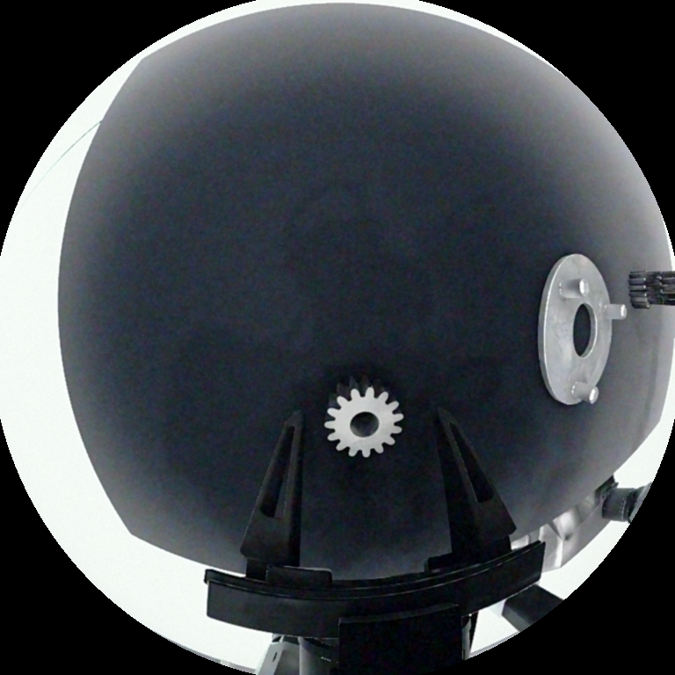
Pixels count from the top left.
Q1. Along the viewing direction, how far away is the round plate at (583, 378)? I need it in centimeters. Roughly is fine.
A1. 14

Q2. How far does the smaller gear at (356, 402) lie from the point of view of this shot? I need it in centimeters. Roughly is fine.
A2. 12

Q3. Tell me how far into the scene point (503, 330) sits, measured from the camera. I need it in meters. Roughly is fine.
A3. 0.14

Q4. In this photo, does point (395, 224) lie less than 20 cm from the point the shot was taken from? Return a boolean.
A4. True

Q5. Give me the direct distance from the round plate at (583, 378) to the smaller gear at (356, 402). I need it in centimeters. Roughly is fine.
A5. 22

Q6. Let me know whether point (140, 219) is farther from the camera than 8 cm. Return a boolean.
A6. True

